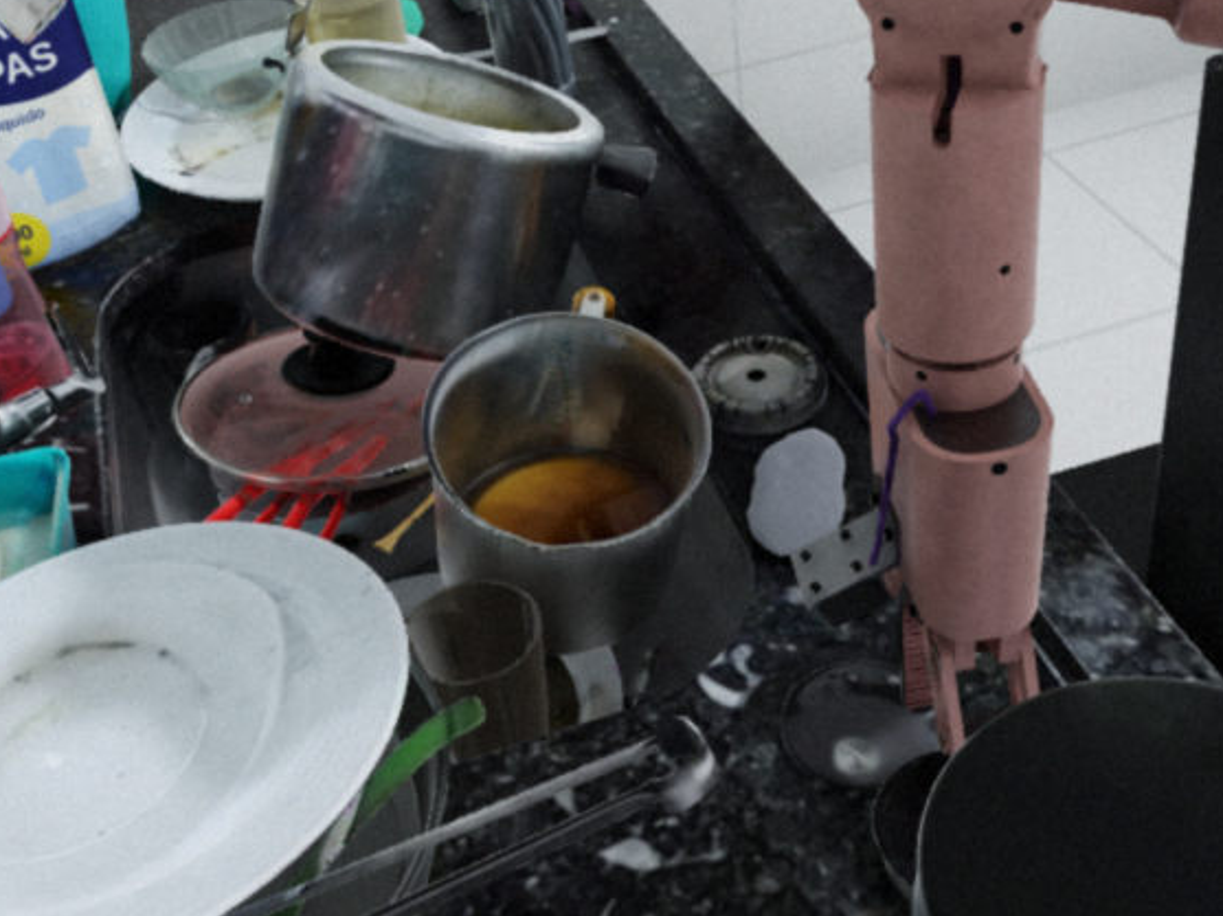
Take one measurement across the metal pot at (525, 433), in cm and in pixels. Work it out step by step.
True size ≈ 18.7 cm
Edge pixels: (549, 312), (597, 649)
Size in the image = √((597 - 549)² + (649 - 312)²) = 340 px
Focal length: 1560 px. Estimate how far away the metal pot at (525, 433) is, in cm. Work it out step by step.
Distance from the camera = focal length · true size / size in the image = 1560 · 18.7 / 340 = 85.8 cm
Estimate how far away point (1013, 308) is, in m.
0.460
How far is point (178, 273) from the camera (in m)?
1.109
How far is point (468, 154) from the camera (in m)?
0.892
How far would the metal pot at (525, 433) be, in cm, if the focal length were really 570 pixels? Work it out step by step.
Distance from the camera = focal length · true size / size in the image = 570 · 18.7 / 340 = 31.4 cm
